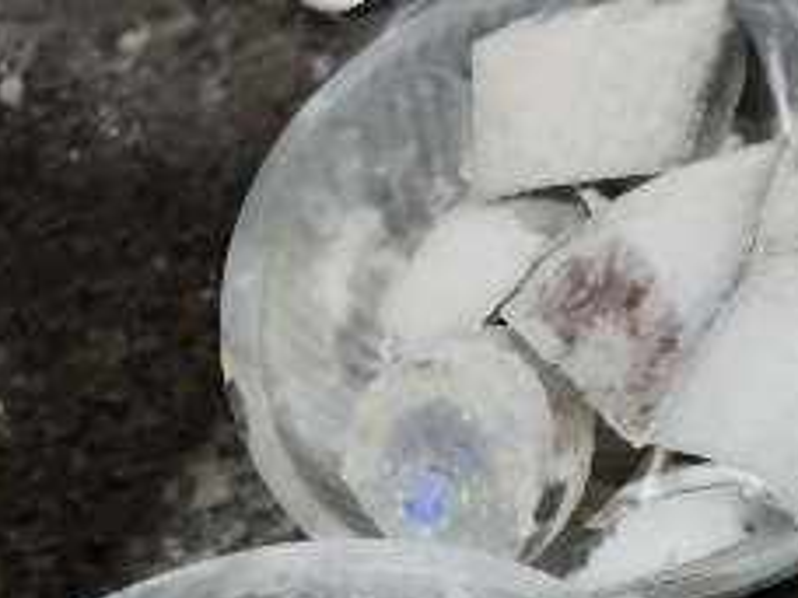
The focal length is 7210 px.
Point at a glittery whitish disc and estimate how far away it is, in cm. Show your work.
Position in the image: (512, 428)
Opposite edges: (388, 370), (556, 538)
Apparent span = sqrt((556 - 388)^2 + (538 - 370)^2) = 238 px
Physical span ≈ 4.8 cm
Distance from the camera = focal length * physical span / apparent span = 7210 * 4.8 / 238 = 145.4 cm
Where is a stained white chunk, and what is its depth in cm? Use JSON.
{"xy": [579, 305], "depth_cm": 141.7}
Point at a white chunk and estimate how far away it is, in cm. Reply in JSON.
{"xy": [771, 386], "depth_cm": 139.0}
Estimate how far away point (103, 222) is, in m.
1.538
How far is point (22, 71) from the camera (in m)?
1.573
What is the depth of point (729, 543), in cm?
139.2
